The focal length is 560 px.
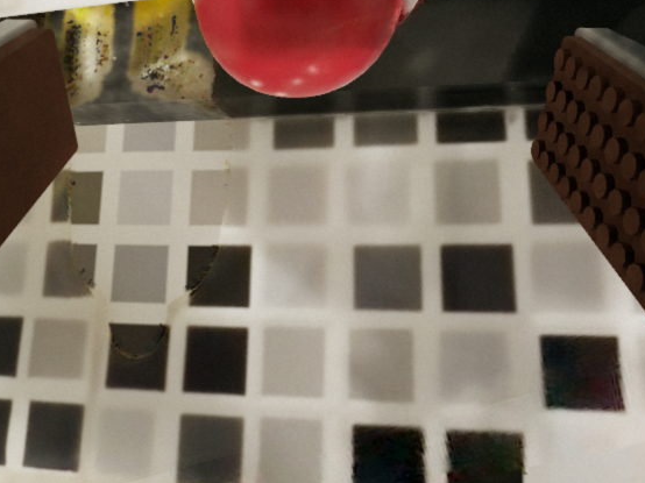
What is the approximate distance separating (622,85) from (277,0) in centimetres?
7.2

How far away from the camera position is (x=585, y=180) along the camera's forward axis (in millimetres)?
74

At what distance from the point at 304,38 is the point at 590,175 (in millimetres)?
69

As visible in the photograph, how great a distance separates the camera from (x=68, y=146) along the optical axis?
0.282 feet

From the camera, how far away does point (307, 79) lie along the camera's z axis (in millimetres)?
130

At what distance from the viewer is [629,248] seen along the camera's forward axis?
0.066 m

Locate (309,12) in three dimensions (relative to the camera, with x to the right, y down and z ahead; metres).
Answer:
(-0.003, -0.048, 0.115)

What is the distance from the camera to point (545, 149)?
0.088 metres

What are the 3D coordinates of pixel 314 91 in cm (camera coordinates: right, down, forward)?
(-0.2, -3.7, 13.7)

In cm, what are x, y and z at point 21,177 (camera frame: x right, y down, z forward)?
(-4.0, -0.9, 7.2)

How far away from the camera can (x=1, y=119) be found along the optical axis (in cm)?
6.6

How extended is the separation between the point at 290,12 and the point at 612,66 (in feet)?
0.221

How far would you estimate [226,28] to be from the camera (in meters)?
0.122

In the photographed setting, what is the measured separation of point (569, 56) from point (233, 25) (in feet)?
0.234

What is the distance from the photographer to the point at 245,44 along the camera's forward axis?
0.401 ft

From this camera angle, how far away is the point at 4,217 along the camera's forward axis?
0.068 metres
